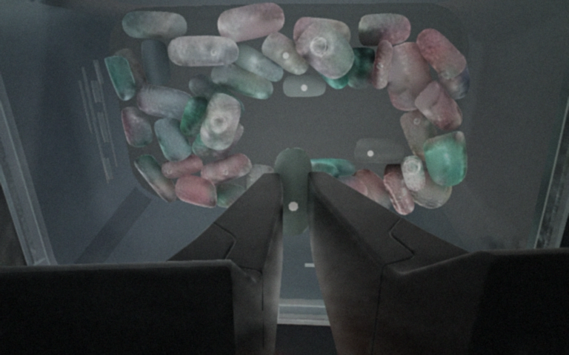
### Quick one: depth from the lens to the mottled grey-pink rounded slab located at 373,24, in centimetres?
15.7 cm

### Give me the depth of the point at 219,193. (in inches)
7.5 in

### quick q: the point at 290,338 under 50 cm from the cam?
Yep

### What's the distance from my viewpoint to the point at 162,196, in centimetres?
19.6 cm

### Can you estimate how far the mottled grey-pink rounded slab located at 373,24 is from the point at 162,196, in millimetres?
110 mm

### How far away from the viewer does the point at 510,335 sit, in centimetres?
4.2 cm

